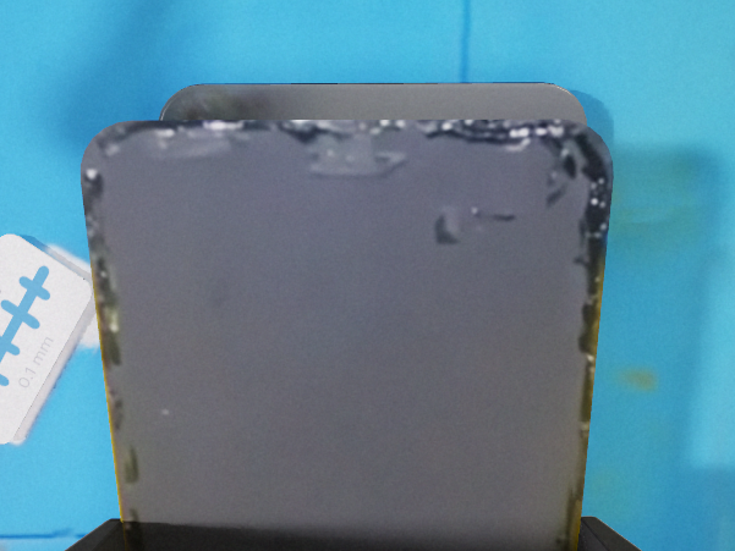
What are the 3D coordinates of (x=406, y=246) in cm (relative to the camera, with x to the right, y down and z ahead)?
(0.6, -0.4, 9.2)

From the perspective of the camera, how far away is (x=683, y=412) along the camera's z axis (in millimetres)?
132

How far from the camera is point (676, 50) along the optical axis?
0.385 ft

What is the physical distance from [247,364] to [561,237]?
0.162 feet

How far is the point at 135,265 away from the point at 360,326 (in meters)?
0.033

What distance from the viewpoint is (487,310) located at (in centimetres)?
9.4

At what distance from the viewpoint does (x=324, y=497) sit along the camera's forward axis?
0.330 feet

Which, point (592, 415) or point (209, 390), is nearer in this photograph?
point (209, 390)

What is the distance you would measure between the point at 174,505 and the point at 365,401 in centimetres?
3.5

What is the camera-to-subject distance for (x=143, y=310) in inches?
3.67

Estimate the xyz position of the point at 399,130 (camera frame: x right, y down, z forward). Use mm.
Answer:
(4, -20, 88)

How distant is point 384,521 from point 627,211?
7.3cm

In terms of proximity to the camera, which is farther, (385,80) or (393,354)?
(385,80)

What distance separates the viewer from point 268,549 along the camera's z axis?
0.337ft

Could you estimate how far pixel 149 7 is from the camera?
4.54 inches

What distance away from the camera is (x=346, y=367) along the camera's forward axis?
0.096 metres

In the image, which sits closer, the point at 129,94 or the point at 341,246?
the point at 341,246

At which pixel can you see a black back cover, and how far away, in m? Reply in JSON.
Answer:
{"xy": [243, 268], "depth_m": 0.092}
